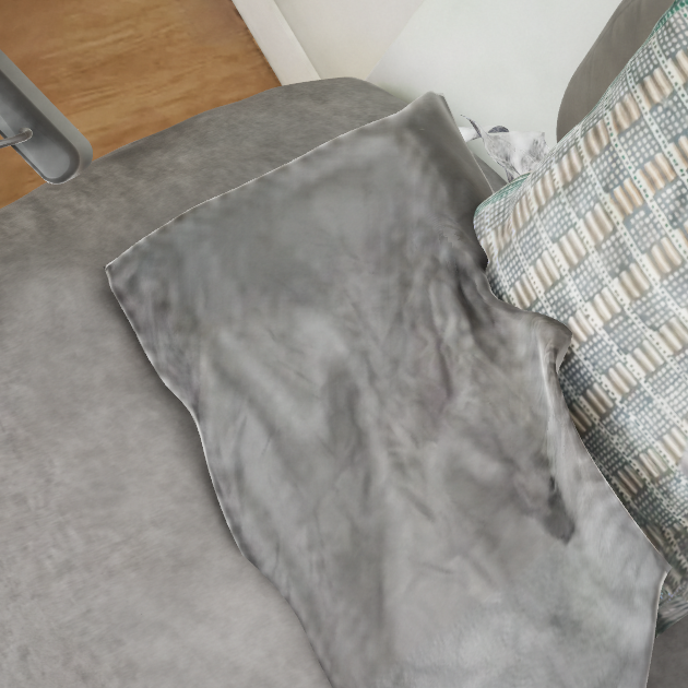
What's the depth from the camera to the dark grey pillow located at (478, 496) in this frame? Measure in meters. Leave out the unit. 1.9
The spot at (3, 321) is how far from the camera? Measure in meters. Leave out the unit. 2.0
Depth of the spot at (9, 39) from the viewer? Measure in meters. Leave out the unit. 2.7
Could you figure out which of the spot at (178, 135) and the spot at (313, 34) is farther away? spot at (313, 34)
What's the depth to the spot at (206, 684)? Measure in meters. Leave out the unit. 1.9
